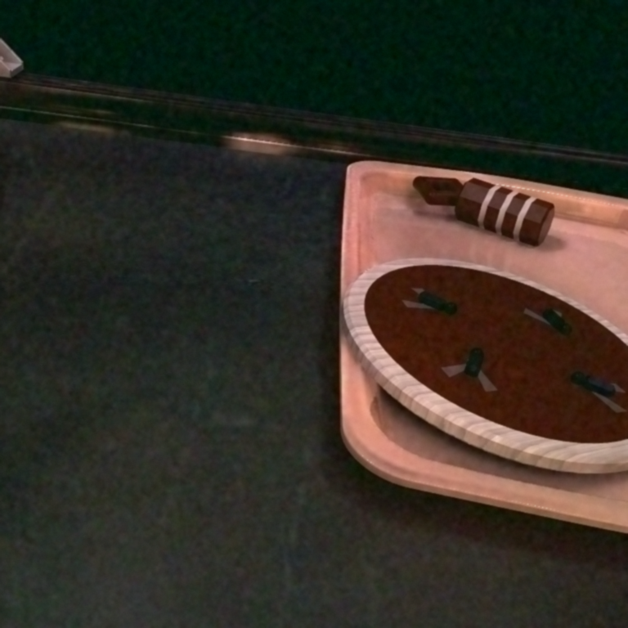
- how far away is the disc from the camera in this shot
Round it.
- 0.22 meters
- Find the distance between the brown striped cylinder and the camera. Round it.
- 0.31 meters
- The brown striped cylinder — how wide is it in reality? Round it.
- 0.02 meters
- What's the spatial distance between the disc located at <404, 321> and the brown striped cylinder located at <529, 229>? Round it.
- 0.11 meters
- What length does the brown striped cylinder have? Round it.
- 0.06 meters
